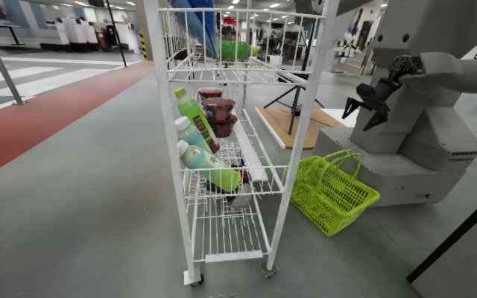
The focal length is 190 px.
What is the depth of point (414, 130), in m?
0.89
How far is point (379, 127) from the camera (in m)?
0.87
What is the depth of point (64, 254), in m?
0.68
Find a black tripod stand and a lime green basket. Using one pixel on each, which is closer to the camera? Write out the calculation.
Black tripod stand: pixel (295, 106), depth: about 174.1 cm
Lime green basket: pixel (340, 221), depth: about 71.5 cm
Compare the depths: 71.5 < 174.1
Answer: lime green basket
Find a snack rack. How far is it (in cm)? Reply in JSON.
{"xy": [323, 33], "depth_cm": 28.0}
